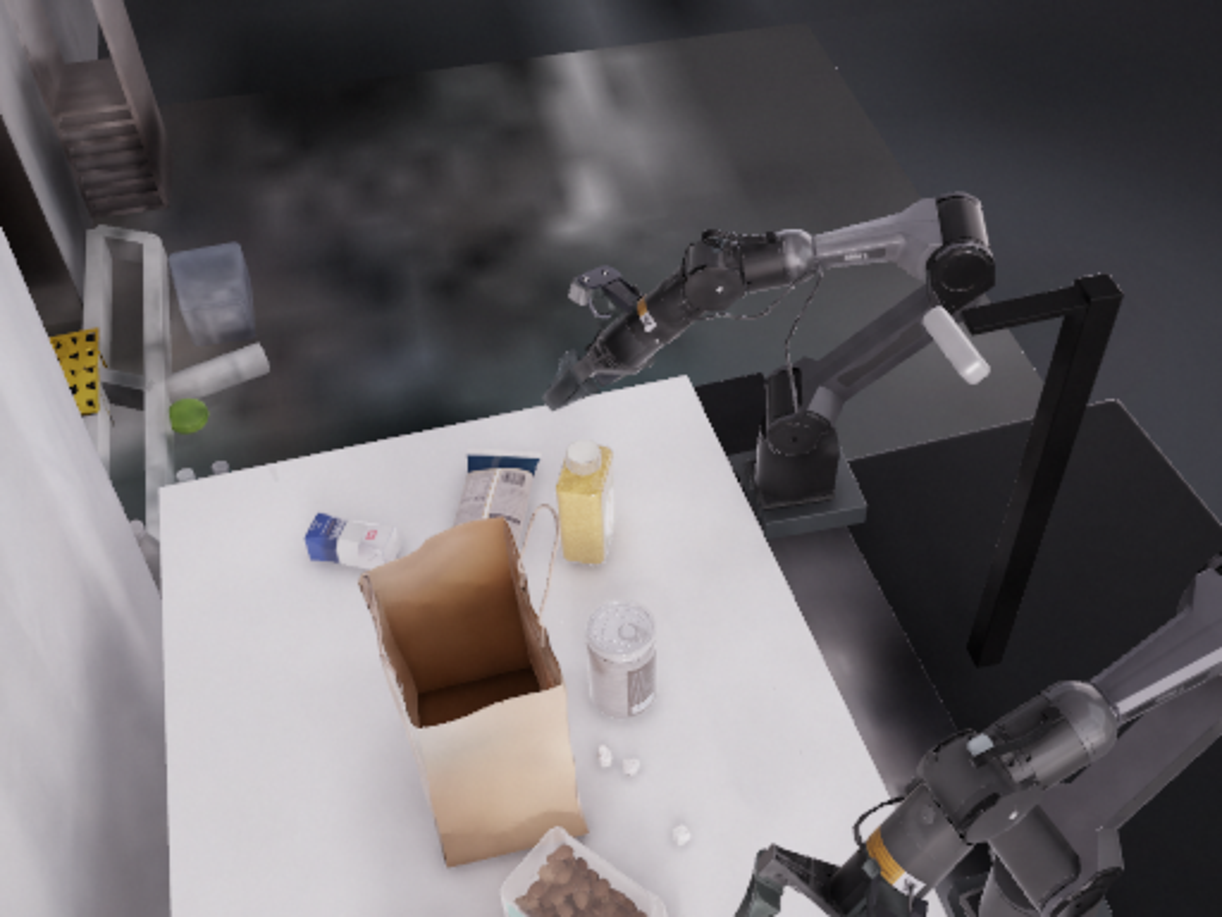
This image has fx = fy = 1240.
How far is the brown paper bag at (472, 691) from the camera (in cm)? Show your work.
Actual size: about 14.3 cm
Endpoints: (398, 710), (560, 669)
Apparent size = sqrt((560 - 398)^2 + (710 - 669)^2) = 167 px
Distance from the camera = focal length * actual size / apparent size = 1240 * 14.3 / 167 = 106.2 cm
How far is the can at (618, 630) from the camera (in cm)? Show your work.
Actual size: about 7.2 cm
Endpoints: (585, 630), (656, 630)
Apparent size = 656 - 585 = 71 px
Distance from the camera = focal length * actual size / apparent size = 1240 * 7.2 / 71 = 125.7 cm
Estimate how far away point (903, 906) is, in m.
0.898
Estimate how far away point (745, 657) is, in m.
1.370
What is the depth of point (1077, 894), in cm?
99.6
